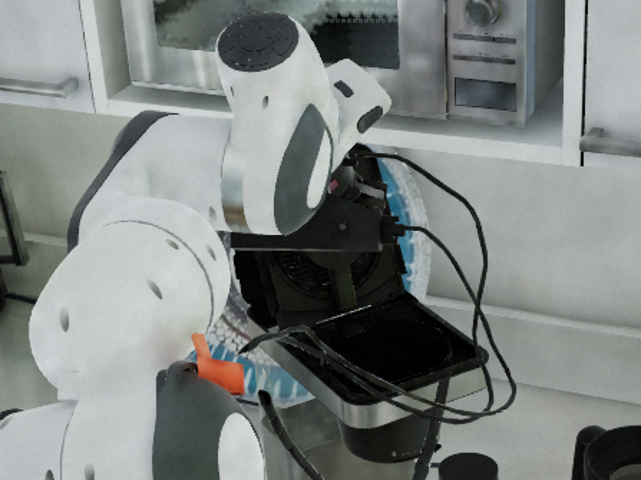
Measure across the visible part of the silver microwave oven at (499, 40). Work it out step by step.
Actual span ~ 8.8 cm
Edge pixels: (447, 40), (534, 40)
Span in the image = 534 - 447 = 87 px
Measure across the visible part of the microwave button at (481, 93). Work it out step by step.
Actual span ~ 6.4 cm
Edge pixels: (456, 91), (516, 97)
Span in the image = sqrt((516 - 456)**2 + (97 - 91)**2) = 60 px
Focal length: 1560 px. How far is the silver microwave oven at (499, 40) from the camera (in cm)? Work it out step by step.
Depth = focal length * actual span / span in the image = 1560 * 8.8 / 87 = 157.8 cm
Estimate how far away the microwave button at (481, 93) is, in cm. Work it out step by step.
Depth = focal length * actual span / span in the image = 1560 * 6.4 / 60 = 166.4 cm
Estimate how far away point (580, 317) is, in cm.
211.2
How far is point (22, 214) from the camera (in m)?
2.508
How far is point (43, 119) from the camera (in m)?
2.387
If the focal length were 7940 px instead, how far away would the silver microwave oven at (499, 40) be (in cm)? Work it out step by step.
Depth = focal length * actual span / span in the image = 7940 * 8.8 / 87 = 803.1 cm
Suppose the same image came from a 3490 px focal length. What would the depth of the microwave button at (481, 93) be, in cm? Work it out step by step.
Depth = focal length * actual span / span in the image = 3490 * 6.4 / 60 = 372.3 cm
